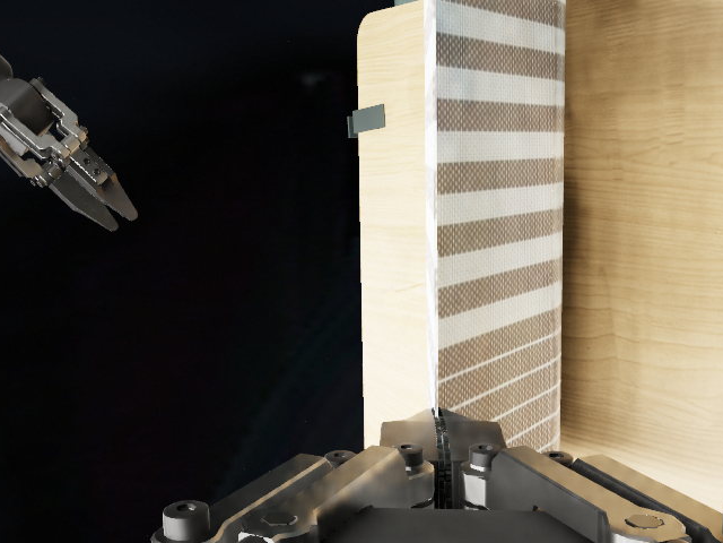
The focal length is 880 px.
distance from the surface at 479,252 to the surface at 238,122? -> 1.26 meters
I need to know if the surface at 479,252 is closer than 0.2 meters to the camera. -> No
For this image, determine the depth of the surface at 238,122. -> 1.55 meters
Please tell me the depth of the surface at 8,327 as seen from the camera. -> 1.45 meters
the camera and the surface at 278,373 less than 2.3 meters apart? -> Yes
